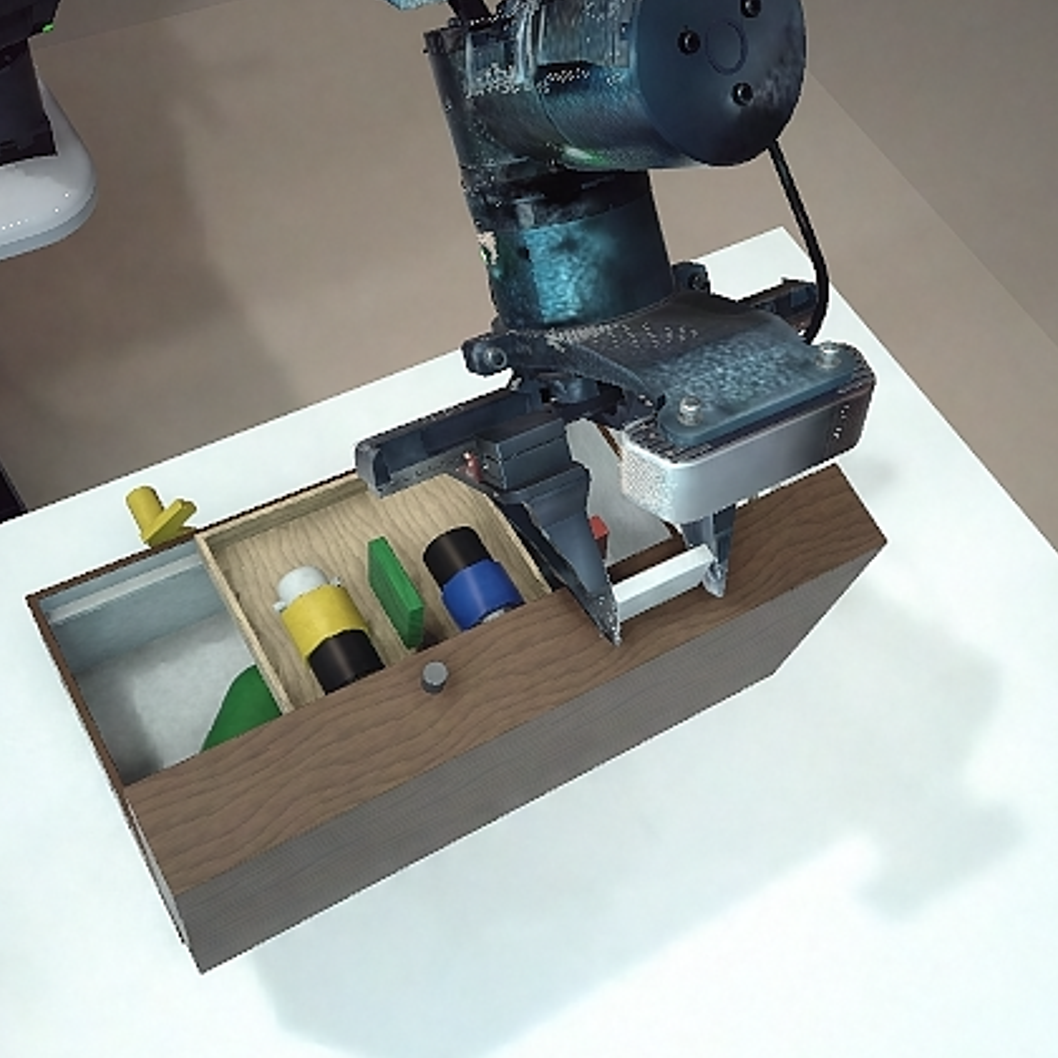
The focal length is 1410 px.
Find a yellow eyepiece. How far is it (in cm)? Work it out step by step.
Location: (323, 646)
Edges: (292, 642), (357, 609)
Apparent span = sqrt((357 - 292)**2 + (642 - 609)**2) = 73 px
Actual span ~ 3.1 cm
Distance from the camera = focal length * actual span / apparent span = 1410 * 3.1 / 73 = 59.9 cm
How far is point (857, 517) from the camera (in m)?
0.537
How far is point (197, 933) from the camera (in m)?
0.479
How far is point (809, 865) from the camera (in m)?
0.699
